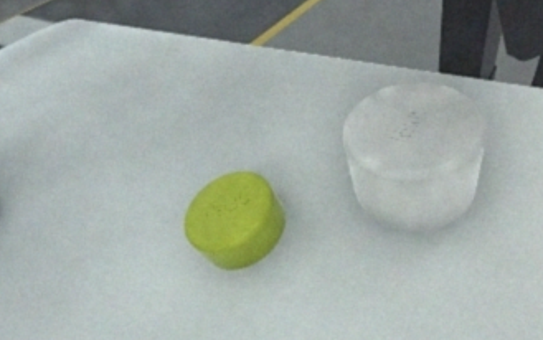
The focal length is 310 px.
pixel (261,251) depth estimate	96 millimetres
pixel (306,312) depth from viewpoint	82 millimetres
camera depth of pixel (292,88)	154 millimetres
lens-to-pixel (301,316) distance	82 millimetres
foreground pick, pixel (520,106) vs pixel (458,131)	Pixel (458,131)
